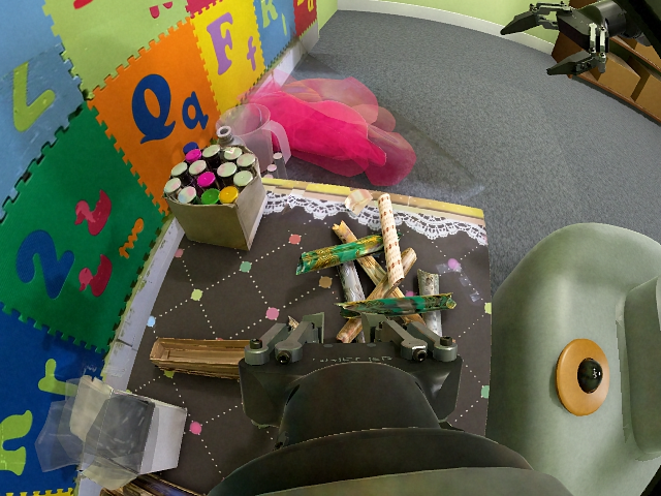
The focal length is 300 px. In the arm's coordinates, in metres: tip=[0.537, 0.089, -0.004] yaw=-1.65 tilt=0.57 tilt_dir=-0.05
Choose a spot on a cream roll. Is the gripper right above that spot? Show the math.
Cream roll: pixel (395, 250)
Spot straight below the gripper: (341, 333)
Offset right in the image ≈ 0.055 m
Offset up in the image ≈ 0.079 m
Image right, in the arm's axes = (cos(yaw), sin(yaw)) = (cos(-1.65), sin(-1.65)) = (-0.079, -0.997)
Image up, in the arm's axes = (-sin(yaw), cos(yaw)) = (0.997, -0.079)
Move = offset right * image right + offset up * image up = 0.055 * (-0.079, -0.997) + 0.079 * (0.997, -0.079) = (0.074, -0.061) m
Target = tip + move = (0.537, 0.089) + (0.074, -0.061) = (0.611, 0.028) m
Distance to move = sqrt(0.074^2 + (-0.061)^2) = 0.096 m
Lined up (within 0.02 m)? 0.096 >= 0.02, so no
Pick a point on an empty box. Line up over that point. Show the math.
Empty box: pixel (186, 358)
Spot straight below the gripper: (341, 333)
Offset right in the image ≈ -0.156 m
Offset up in the image ≈ -0.029 m
Image right, in the arm's axes = (cos(yaw), sin(yaw)) = (cos(-1.65), sin(-1.65)) = (-0.079, -0.997)
Image up, in the arm's axes = (-sin(yaw), cos(yaw)) = (0.997, -0.079)
Move = offset right * image right + offset up * image up = -0.156 * (-0.079, -0.997) + (-0.029) * (0.997, -0.079) = (-0.017, 0.158) m
Target = tip + move = (0.537, 0.089) + (-0.017, 0.158) = (0.520, 0.247) m
Distance to move = sqrt((-0.017)^2 + 0.158^2) = 0.159 m
Already lined up (within 0.02 m)? 0.159 >= 0.02, so no
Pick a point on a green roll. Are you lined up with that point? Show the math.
Green roll: pixel (352, 250)
Spot straight below the gripper: (341, 333)
Offset right in the image ≈ 0.013 m
Offset up in the image ≈ 0.085 m
Image right, in the arm's axes = (cos(yaw), sin(yaw)) = (cos(-1.65), sin(-1.65)) = (-0.079, -0.997)
Image up, in the arm's axes = (-sin(yaw), cos(yaw)) = (0.997, -0.079)
Move = offset right * image right + offset up * image up = 0.013 * (-0.079, -0.997) + 0.085 * (0.997, -0.079) = (0.084, -0.020) m
Target = tip + move = (0.537, 0.089) + (0.084, -0.020) = (0.621, 0.069) m
Distance to move = sqrt(0.084^2 + (-0.020)^2) = 0.086 m
Lined up (within 0.02 m)? 0.086 >= 0.02, so no
